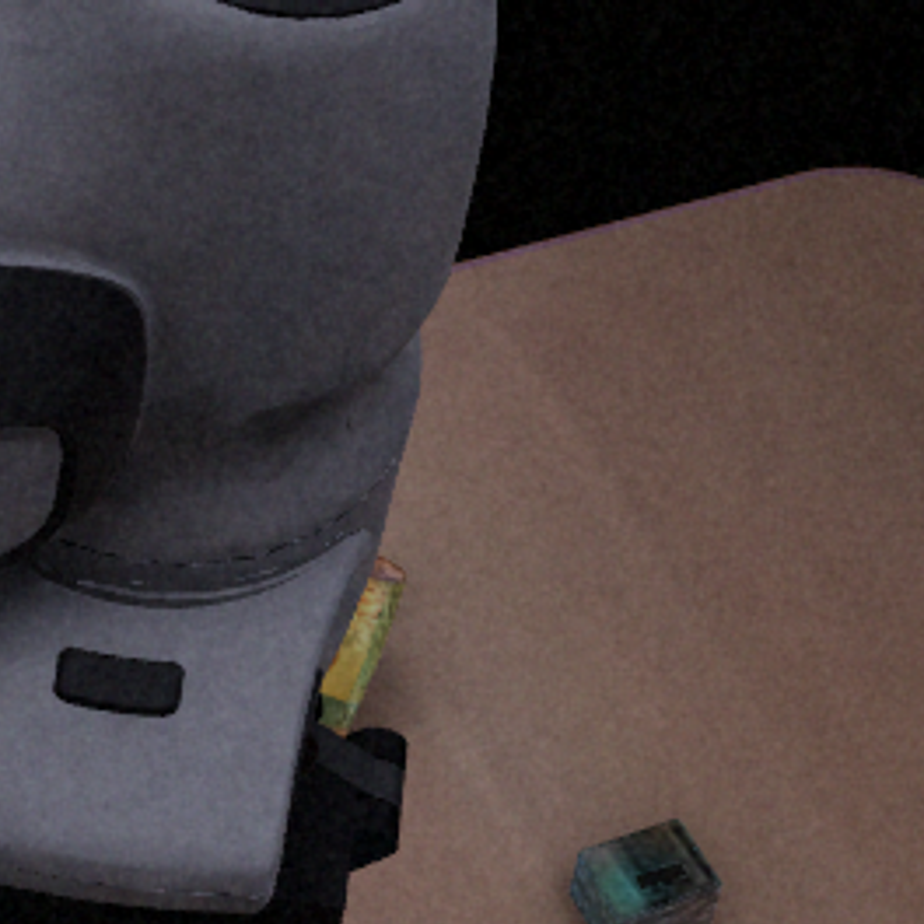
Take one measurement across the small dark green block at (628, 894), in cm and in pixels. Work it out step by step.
Real span ≈ 3.8 cm
Edge pixels: (578, 913), (710, 865)
Span in pixels = √((710 − 578)² + (913 − 865)²) = 140 px
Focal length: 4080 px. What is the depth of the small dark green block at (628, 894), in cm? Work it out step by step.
Distance from the camera = focal length × real span / span in pixels = 4080 × 3.8 / 140 = 110.7 cm
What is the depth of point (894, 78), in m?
1.46
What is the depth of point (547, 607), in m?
1.19
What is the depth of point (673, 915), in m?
1.10
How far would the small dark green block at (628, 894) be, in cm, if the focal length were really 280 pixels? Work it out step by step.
Distance from the camera = focal length × real span / span in pixels = 280 × 3.8 / 140 = 7.6 cm
